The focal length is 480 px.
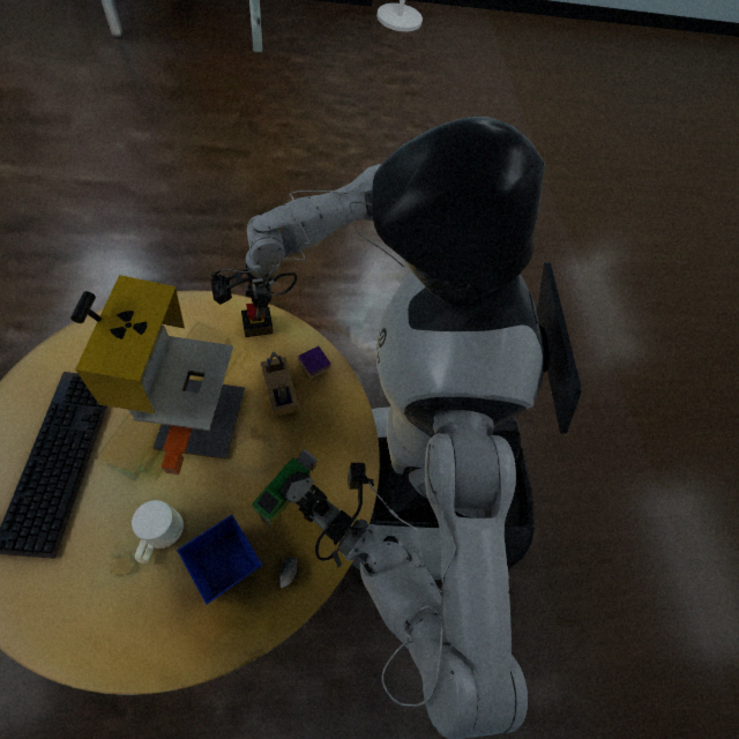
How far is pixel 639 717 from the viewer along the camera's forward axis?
1.699 meters

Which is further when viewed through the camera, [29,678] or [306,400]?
[29,678]

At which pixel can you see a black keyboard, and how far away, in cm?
(79, 409), 120.1 cm

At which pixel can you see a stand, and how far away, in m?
(193,411), 1.031 m

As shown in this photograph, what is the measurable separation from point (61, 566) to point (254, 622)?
0.439 meters

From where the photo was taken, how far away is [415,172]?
0.542m

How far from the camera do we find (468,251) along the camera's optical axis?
1.882ft

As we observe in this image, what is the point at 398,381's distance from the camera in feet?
2.605

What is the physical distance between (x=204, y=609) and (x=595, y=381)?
79.94 inches

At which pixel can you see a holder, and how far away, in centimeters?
(269, 379), 128.2 centimeters

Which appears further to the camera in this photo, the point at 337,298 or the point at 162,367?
the point at 337,298

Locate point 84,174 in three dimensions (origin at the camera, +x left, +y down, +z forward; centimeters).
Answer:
(153.8, -105.2, 259.7)

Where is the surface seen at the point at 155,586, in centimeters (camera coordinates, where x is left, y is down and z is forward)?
(46.9, 47.5, 105.3)

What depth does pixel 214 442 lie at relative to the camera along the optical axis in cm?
121.2

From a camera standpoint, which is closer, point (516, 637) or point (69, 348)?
point (69, 348)

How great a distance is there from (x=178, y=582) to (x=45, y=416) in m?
0.526

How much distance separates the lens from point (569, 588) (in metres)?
1.881

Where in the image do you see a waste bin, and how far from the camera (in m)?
(221, 565), 1.083 m

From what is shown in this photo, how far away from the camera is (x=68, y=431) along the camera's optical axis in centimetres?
116.5

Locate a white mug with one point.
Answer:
[150, 521]

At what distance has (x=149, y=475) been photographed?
1164mm

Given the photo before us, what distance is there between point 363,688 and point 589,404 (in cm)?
156.1
